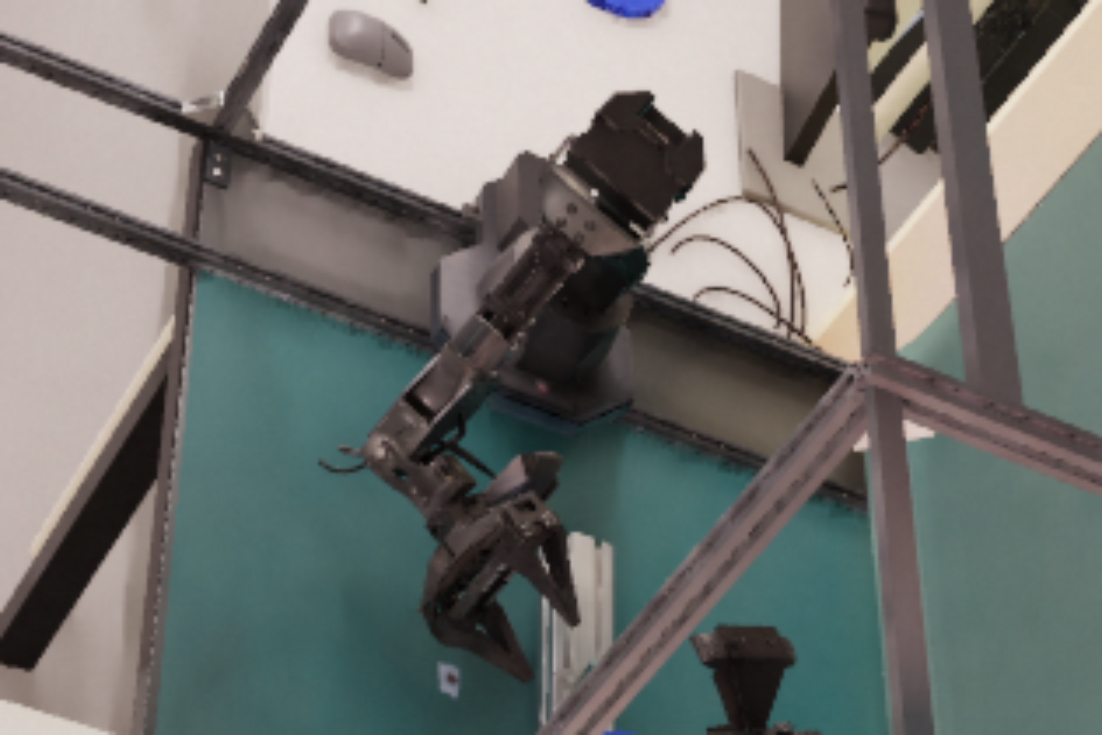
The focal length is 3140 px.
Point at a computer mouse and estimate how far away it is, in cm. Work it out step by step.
Position in the image: (369, 29)
Edge pixels: (329, 25), (412, 58)
Apparent span = sqrt((412 - 329)**2 + (58 - 25)**2) = 89 px
True span ~ 9.2 cm
Distance from the camera = focal length * true span / apparent span = 3140 * 9.2 / 89 = 324.6 cm
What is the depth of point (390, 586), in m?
2.688
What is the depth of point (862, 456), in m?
3.126
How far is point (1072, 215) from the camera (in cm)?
292.4
